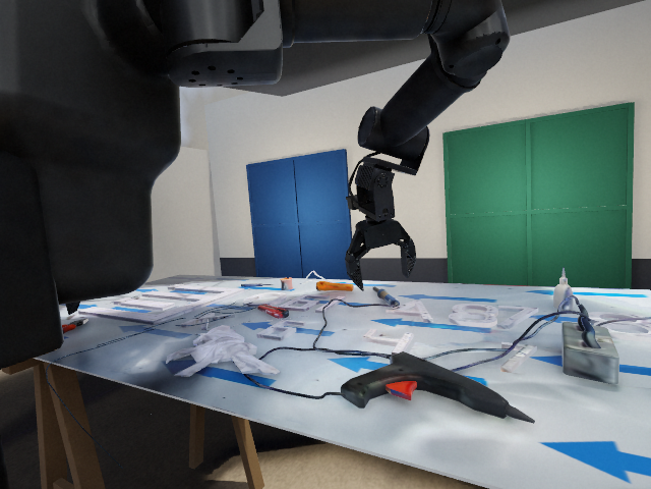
Which is nearer in depth, the gray power strip at (597, 369) or the spot at pixel (249, 299)?
gray power strip at (597, 369)
I need to know: is the white cloth at (211, 342) nearer the camera than the black glue gun at (402, 382) is? Reply YES or NO.
NO
How much farther into the scene does the spot at pixel (51, 400) lie than the spot at pixel (396, 129), in m? Digits only.
0.486
Tell me the distance between the camera and the spot at pixel (67, 154). I need it in m. Digits only.
0.333
What's the camera depth reading for the spot at pixel (55, 286), in m? Digits only.
0.335
How much further from the lens than the spot at pixel (146, 269) is the spot at pixel (91, 471), in m? Digits only.
0.606
